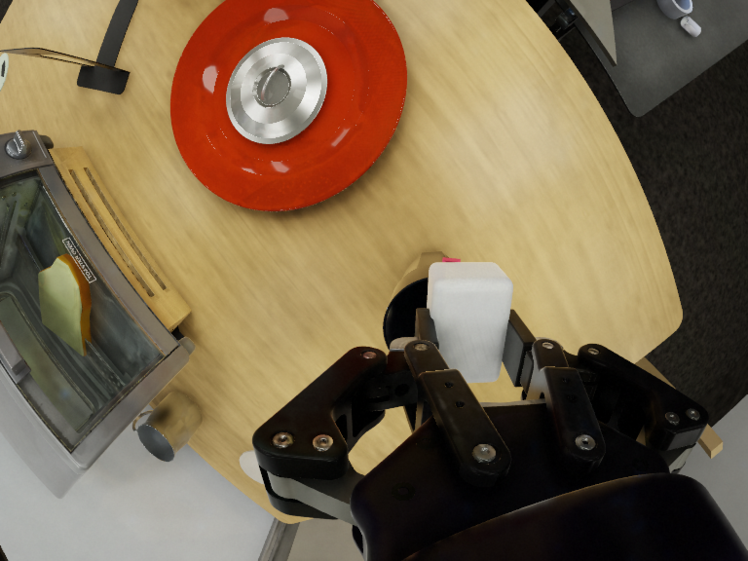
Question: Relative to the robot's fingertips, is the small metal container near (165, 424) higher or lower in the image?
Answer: lower

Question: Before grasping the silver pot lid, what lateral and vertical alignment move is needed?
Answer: 6.0 inches left / 5.9 inches up

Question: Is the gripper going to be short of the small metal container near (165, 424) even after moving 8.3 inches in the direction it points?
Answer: no

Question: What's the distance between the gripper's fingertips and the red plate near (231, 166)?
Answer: 11.4 inches

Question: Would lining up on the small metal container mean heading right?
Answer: no

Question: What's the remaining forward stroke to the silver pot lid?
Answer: 7.2 inches

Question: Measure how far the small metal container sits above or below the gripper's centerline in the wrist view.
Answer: 9.4 inches down

